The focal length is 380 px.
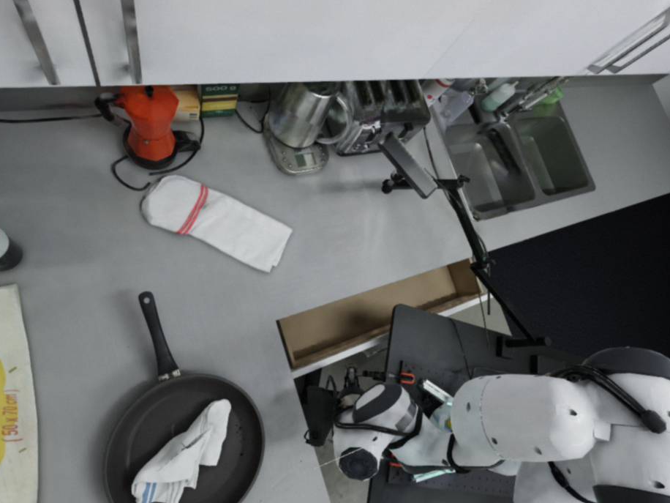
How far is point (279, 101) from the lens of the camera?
40.63 inches

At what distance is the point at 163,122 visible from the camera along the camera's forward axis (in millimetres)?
815

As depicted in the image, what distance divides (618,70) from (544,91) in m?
0.395

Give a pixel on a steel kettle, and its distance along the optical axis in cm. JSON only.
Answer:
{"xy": [309, 111], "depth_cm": 97.9}

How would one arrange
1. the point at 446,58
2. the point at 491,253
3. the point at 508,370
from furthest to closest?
the point at 491,253
the point at 508,370
the point at 446,58

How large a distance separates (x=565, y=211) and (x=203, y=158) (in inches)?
56.11

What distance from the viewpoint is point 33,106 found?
35.80 inches

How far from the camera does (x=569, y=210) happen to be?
1594 mm

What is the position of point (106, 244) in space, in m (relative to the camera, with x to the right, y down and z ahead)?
(-0.528, -0.015, 0.903)

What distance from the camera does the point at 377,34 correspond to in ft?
1.862

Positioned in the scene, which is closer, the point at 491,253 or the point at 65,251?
the point at 65,251

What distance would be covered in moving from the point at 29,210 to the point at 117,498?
0.633m

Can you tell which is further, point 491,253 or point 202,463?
point 491,253

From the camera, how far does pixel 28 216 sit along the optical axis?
2.826ft

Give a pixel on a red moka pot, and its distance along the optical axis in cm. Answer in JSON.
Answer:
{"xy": [150, 120], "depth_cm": 79.5}

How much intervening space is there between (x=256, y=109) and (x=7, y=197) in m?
0.638

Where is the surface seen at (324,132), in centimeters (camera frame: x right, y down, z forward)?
(-3.2, -37.7, 122.0)

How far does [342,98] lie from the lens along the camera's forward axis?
0.975m

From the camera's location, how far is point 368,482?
1895mm
